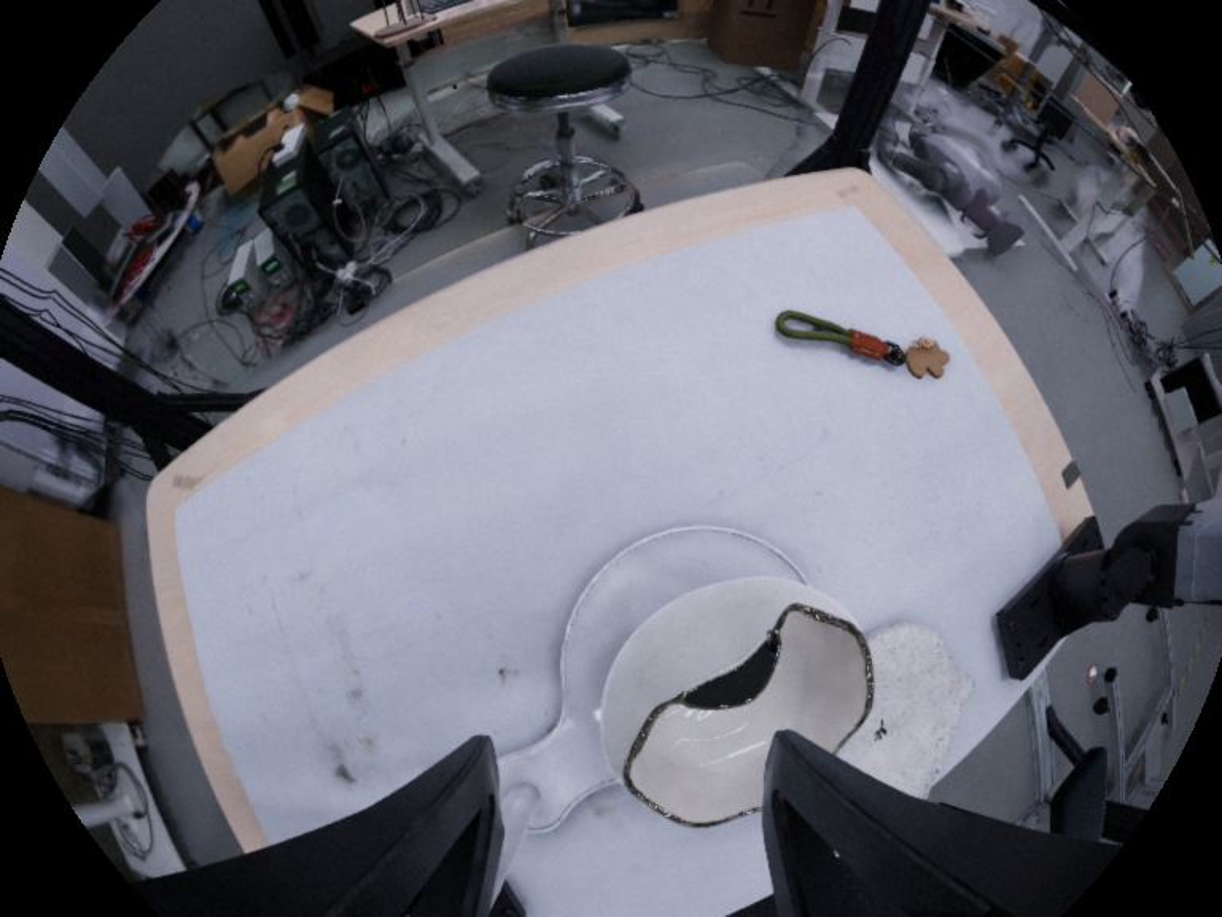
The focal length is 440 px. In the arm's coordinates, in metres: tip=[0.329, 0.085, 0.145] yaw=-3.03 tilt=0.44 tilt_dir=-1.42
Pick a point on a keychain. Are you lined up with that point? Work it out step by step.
Keychain: pixel (875, 349)
Where the gripper would land: (624, 670)
Offset right in the image ≈ 0.211 m
Offset up in the image ≈ 0.211 m
Image right, in the arm's axes = (cos(yaw), sin(yaw)) = (cos(-3.03), sin(-3.03)) = (-0.994, -0.111)
Image up, in the arm's axes = (-sin(yaw), cos(yaw)) = (0.111, -0.994)
Move = offset right × image right + offset up × image up = 0.211 × (-0.994, -0.111) + 0.211 × (0.111, -0.994) = (-0.186, -0.233) m
Goal = tip + move = (0.329, 0.085) + (-0.186, -0.233) = (0.143, -0.148) m
Length of the move = √((-0.186)² + (-0.233)²) = 0.298 m
Lined up (within 0.02 m)? 0.298 ≥ 0.02, so no
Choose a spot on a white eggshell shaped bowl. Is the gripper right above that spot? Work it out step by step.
White eggshell shaped bowl: pixel (689, 718)
Where the gripper would land: (624, 670)
Offset right in the image ≈ 0.040 m
Offset up in the image ≈ -0.046 m
Image right, in the arm's axes = (cos(yaw), sin(yaw)) = (cos(-3.03), sin(-3.03)) = (-0.994, -0.111)
Image up, in the arm's axes = (-sin(yaw), cos(yaw)) = (0.111, -0.994)
Move = offset right × image right + offset up × image up = 0.040 × (-0.994, -0.111) + (-0.046) × (0.111, -0.994) = (-0.045, 0.041) m
Goal = tip + move = (0.329, 0.085) + (-0.045, 0.041) = (0.284, 0.126) m
Length of the move = √((-0.045)² + 0.041²) = 0.061 m
Lined up (within 0.02 m)? 0.061 ≥ 0.02, so no
